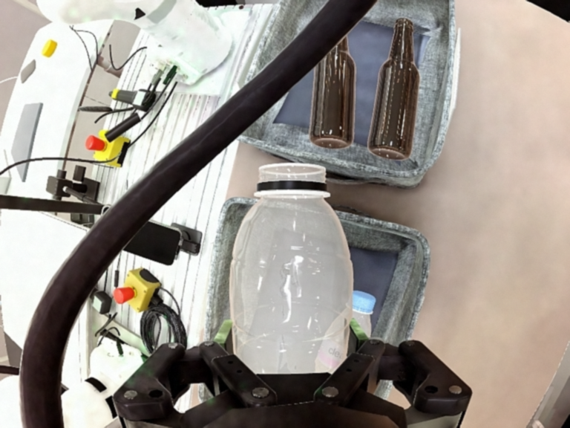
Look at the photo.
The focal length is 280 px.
### What's the camera depth reading for the phone stand at <185, 241>?
roughly 541 mm

### From the camera's point of view, which is nearer: the grey slab at <24, 133> or the brown glass bottle at <338, 65>?
the brown glass bottle

### Tell me the distance from the viewpoint to the emergency stop button at <139, 284>.
roughly 529 mm

### Tell me which of the spot at <462, 349> and the small box at <100, 298> sits nearer to the lens.
the spot at <462, 349>

### Is the spot at <381, 328> out past 620 mm from the camera? Yes or no?
no

### Estimate the distance from the camera to the spot at <444, 51>.
roughly 303 mm

### Based on this photo, what's the distance between the emergency stop button at <139, 284> and the phone stand at <185, 241>?
roughly 142 mm

### Who's farther from the camera here, the spot at <525, 100> or the spot at <195, 310>?
the spot at <195, 310>

